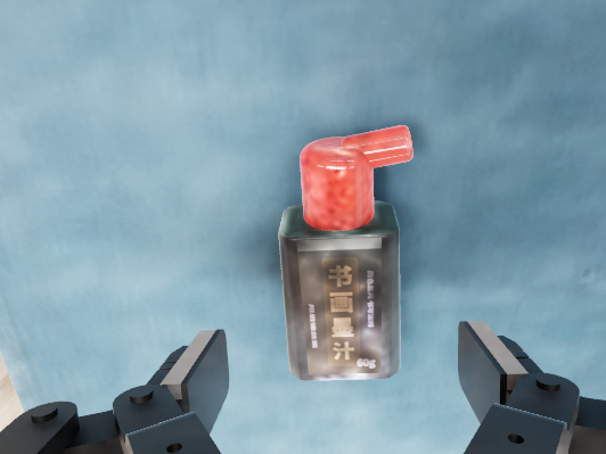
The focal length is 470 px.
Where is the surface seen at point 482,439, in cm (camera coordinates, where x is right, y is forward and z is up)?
(2.9, 7.5, -3.5)

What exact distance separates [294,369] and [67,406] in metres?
0.106

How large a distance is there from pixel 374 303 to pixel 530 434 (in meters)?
0.100

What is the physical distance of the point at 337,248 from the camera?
0.165 m

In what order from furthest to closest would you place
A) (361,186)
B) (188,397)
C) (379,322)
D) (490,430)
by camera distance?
(379,322) → (361,186) → (188,397) → (490,430)

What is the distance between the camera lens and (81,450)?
0.098 metres

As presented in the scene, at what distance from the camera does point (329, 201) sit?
159 millimetres

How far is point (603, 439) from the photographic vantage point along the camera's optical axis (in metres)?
0.091

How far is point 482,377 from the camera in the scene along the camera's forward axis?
0.396 feet

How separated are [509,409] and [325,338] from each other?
0.106 metres

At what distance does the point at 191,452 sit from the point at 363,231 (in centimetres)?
10.2

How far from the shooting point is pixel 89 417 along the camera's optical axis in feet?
0.356

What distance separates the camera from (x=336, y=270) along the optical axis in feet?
0.555

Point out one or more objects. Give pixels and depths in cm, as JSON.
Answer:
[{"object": "black bottle", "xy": [353, 310], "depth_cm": 17.7}]

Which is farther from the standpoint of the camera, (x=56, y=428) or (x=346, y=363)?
(x=346, y=363)

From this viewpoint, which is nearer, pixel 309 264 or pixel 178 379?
pixel 178 379

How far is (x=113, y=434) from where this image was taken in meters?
0.101

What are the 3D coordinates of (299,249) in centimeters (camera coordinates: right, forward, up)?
(-0.1, 16.6, -0.8)
